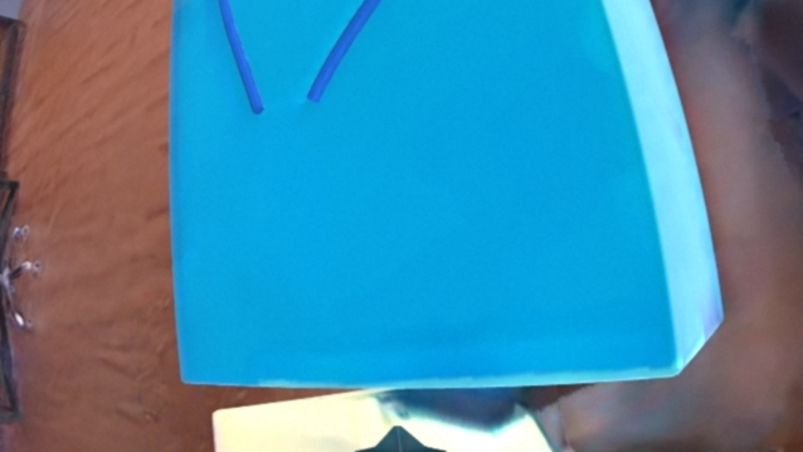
**closest to fingertips? the surface at (303, 222) / the surface at (186, 254)
[A] the surface at (303, 222) [B] the surface at (186, 254)**
[A] the surface at (303, 222)

**Measure how far the blue cord sits above or below the gripper's centerline in the wrist view.
[A] down: 14.4 cm [B] up: 14.4 cm**
[B] up: 14.4 cm

**How far should I advance the hand so its fingertips are level with the blue cord?
[A] 2.4 cm [B] 5.2 cm**
[A] 2.4 cm

